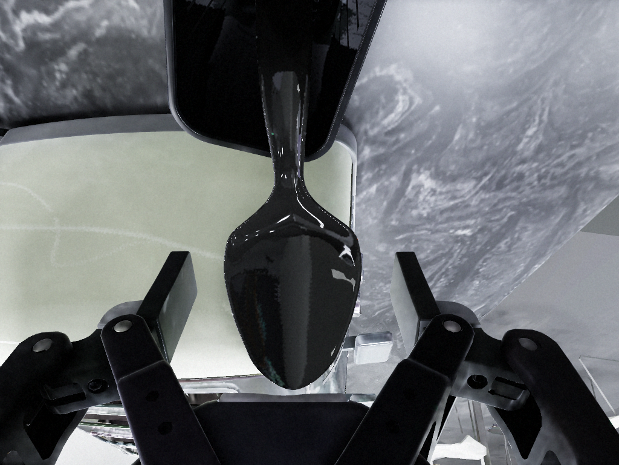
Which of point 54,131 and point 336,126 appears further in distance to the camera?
point 54,131

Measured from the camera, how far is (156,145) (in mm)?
243

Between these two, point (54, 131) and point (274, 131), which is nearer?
point (274, 131)

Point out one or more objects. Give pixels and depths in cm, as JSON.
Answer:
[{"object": "black spoon", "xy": [301, 292], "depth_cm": 17.0}]

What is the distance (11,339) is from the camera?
0.18 meters

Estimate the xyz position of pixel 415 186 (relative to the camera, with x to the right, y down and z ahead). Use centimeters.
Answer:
(8.6, -3.7, 31.7)

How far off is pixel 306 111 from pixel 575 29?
0.596ft

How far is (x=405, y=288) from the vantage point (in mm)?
131

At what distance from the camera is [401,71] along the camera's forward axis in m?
0.24

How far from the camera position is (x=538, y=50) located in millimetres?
228

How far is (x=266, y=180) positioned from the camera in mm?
225

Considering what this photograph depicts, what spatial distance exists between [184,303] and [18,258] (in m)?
0.12

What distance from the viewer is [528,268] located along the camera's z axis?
1.312 feet

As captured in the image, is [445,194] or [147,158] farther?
[445,194]

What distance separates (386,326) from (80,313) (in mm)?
404

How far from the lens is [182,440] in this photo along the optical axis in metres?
0.08

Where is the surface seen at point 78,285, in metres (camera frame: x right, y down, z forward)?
(-0.114, 0.026, 0.193)

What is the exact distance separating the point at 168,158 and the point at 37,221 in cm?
7.8
